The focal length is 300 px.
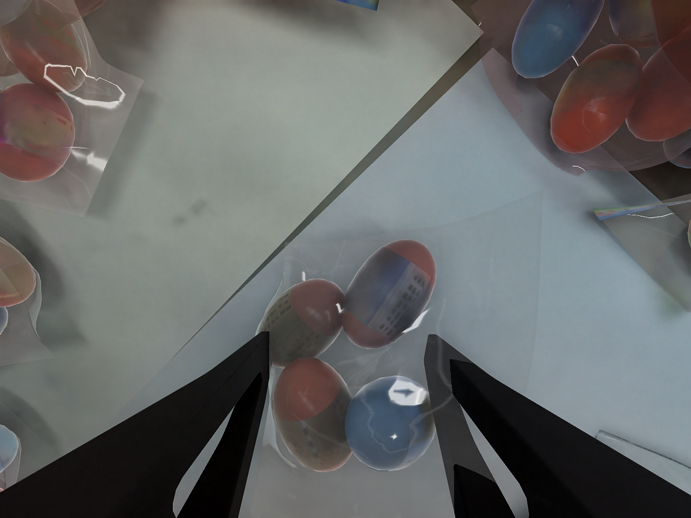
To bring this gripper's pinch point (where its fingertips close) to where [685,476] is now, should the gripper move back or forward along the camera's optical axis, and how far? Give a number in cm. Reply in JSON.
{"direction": "forward", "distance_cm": 3.2}

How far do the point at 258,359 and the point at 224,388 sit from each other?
2.5 cm

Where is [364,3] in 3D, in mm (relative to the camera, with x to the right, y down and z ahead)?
(8, -105, 122)

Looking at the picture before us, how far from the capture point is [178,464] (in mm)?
55

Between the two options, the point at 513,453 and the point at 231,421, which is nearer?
the point at 513,453

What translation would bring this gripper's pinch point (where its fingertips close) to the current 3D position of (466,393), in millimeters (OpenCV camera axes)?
(31, 2, -36)

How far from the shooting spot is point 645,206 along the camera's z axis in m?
0.133

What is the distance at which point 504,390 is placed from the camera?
0.071 m

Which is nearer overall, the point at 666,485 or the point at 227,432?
the point at 666,485

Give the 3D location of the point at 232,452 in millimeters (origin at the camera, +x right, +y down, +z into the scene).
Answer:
(-33, 57, 88)

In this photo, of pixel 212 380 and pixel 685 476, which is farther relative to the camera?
pixel 685 476

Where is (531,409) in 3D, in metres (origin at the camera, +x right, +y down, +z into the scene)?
(0.040, 0.033, 0.064)

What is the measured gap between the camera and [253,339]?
102 millimetres

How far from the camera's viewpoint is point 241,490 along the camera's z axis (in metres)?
0.087

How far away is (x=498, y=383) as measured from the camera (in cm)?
7.5

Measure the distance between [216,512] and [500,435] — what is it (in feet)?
0.247

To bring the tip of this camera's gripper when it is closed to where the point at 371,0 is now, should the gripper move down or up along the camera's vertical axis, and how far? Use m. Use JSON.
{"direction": "up", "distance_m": 0.139}

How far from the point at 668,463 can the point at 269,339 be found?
0.208 metres

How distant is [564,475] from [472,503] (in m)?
0.047

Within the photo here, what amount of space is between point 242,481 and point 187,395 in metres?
0.041

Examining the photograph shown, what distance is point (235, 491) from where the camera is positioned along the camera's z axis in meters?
0.082

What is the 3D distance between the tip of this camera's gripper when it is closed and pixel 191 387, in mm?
58

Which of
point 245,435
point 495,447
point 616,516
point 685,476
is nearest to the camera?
point 616,516

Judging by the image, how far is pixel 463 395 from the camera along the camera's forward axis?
79 mm

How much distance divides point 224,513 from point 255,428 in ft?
0.072

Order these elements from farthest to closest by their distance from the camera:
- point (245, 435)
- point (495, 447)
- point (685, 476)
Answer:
point (685, 476) → point (245, 435) → point (495, 447)

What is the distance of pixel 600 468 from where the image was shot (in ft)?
0.158
